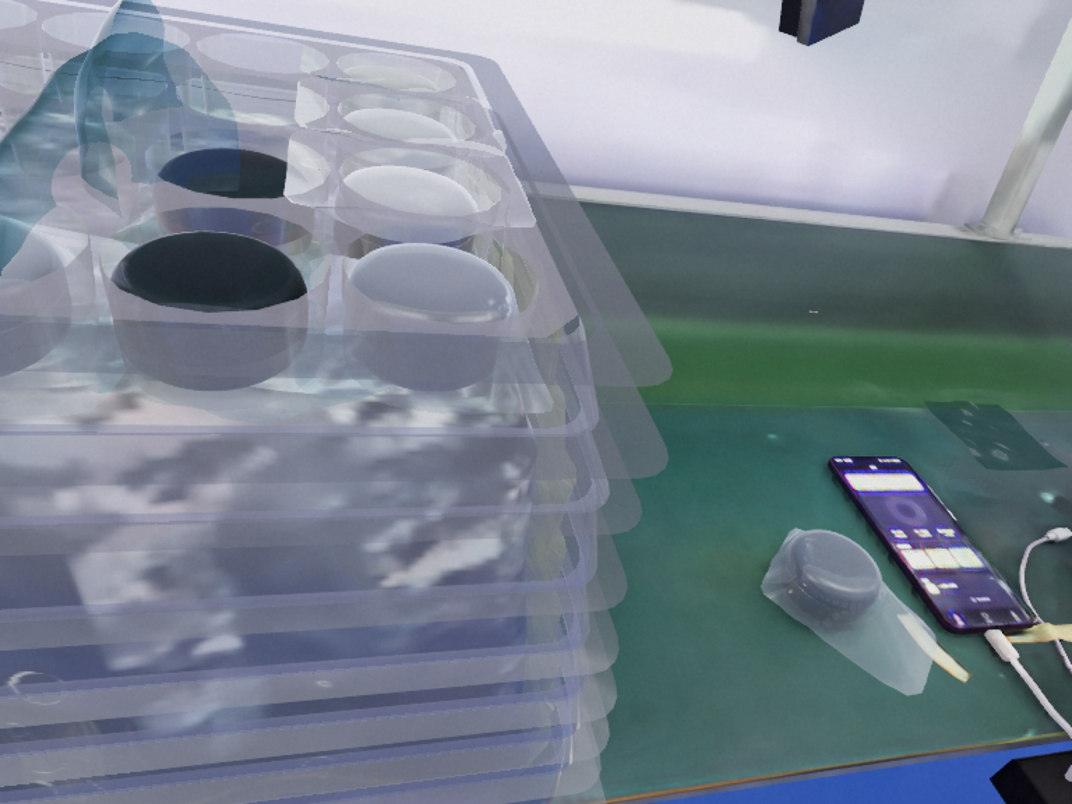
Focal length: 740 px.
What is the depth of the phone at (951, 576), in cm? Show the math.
Real span ≈ 17.2 cm
Endpoints: (852, 456), (1018, 657)
Apparent span = √((1018 − 852)² + (657 − 456)²) = 261 px
Distance = focal length × real span / apparent span = 740 × 17.2 / 261 = 48.8 cm
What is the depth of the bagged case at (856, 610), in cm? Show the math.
Real span ≈ 5.4 cm
Endpoints: (830, 645), (882, 576)
Apparent span = √((882 − 830)² + (645 − 576)²) = 86 px
Distance = focal length × real span / apparent span = 740 × 5.4 / 86 = 46.5 cm
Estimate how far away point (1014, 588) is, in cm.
50.6
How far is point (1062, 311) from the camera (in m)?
0.915
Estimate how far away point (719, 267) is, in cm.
82.2
